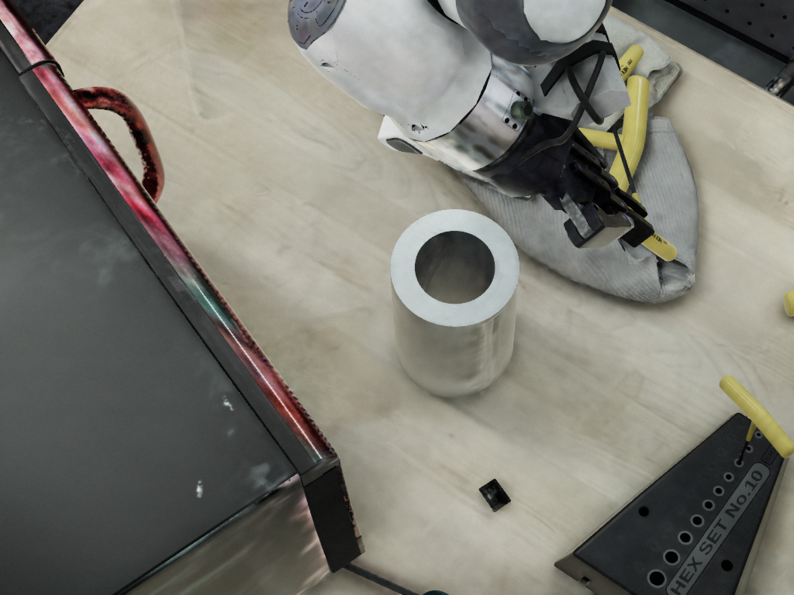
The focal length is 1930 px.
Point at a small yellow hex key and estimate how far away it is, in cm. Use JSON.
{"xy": [635, 56], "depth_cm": 171.0}
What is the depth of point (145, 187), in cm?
160.3
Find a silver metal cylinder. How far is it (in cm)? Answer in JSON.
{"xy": [449, 328], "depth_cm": 148.4}
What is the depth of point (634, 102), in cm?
168.6
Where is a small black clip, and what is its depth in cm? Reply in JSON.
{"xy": [498, 500], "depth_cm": 158.1}
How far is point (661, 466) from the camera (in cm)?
159.3
